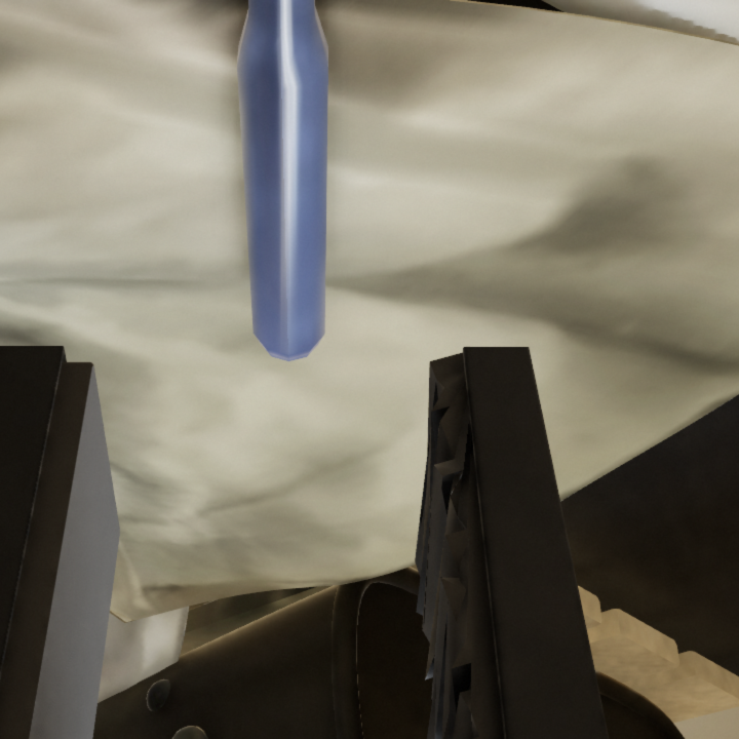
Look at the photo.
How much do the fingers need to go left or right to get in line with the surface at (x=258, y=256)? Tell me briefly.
Looks like 0.002 m left.
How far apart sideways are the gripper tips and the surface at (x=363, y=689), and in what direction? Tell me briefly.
Estimate: 0.015 m right.
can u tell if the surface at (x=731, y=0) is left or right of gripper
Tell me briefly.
Right, that's it.
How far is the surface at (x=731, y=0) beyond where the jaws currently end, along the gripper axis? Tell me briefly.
0.044 m more.
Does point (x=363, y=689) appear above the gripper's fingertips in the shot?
No.
